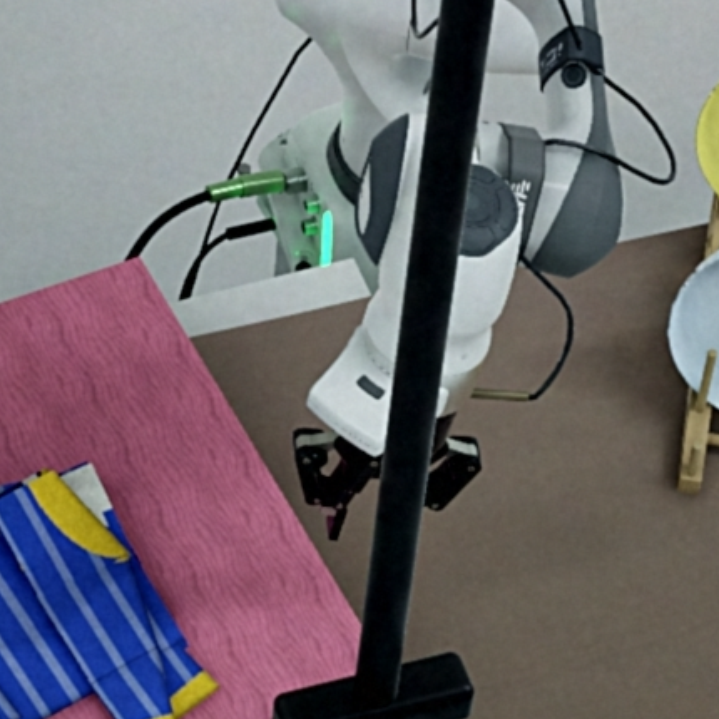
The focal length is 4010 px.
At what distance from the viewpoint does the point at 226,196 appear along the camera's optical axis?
11.356 feet

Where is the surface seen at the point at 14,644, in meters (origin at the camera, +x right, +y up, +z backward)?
(-0.254, -0.209, -2.960)

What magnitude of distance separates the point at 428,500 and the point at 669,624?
34.7 centimetres

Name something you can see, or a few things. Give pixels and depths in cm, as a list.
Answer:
- wooden plate rack [689, 484]: 324.2 cm

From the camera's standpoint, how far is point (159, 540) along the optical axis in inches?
120.12

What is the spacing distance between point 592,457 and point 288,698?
1.29 meters

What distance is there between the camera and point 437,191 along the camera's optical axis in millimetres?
1691

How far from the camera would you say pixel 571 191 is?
2.76 m

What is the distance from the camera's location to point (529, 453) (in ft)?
10.71

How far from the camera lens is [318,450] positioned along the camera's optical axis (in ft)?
9.35

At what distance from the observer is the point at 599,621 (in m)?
3.17

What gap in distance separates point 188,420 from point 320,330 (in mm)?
240

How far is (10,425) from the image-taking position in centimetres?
310.9

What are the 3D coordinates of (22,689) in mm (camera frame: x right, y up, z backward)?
(-246, -241, -2946)
